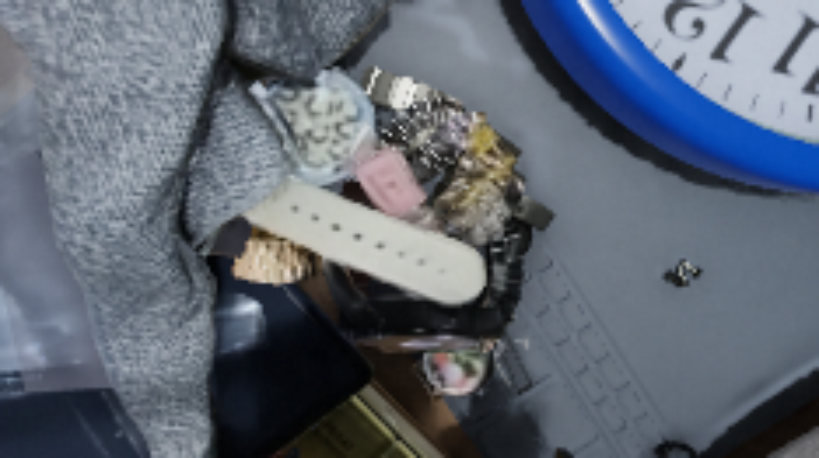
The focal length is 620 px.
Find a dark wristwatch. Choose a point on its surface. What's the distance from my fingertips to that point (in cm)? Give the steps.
Where the fingertips would meet: pixel (427, 450), depth ≈ 15.3 cm
Dark wristwatch: pixel (463, 330), depth ≈ 19.4 cm
Forward = object depth - fingertip depth = 19.4 - 15.3 = 4.1 cm
Right of the fingertips ≈ 1.4 cm
Down from the fingertips ≈ -1.9 cm
Distance = sqrt(forward^2 + right^2 + down^2) = sqrt(4.1^2 + 1.4^2 + (-1.9)^2) = 4.7 cm
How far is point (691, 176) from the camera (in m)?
0.239
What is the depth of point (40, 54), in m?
0.152
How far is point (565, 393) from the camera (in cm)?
24.5
